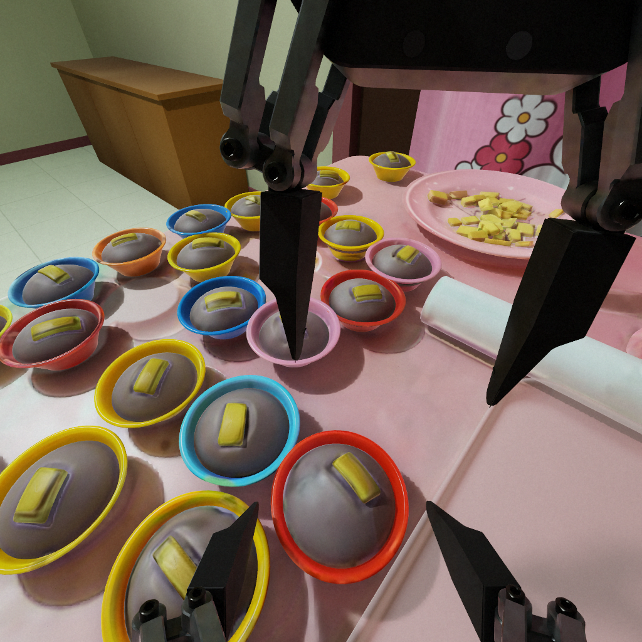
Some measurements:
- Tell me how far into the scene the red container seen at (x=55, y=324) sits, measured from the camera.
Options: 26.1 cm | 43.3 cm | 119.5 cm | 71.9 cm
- 26.1 cm
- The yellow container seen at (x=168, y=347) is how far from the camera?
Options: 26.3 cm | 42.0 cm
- 26.3 cm
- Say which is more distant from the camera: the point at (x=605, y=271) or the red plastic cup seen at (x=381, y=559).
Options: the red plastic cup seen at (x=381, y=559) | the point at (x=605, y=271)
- the red plastic cup seen at (x=381, y=559)
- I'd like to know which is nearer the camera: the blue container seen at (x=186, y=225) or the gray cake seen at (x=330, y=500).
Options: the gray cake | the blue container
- the gray cake
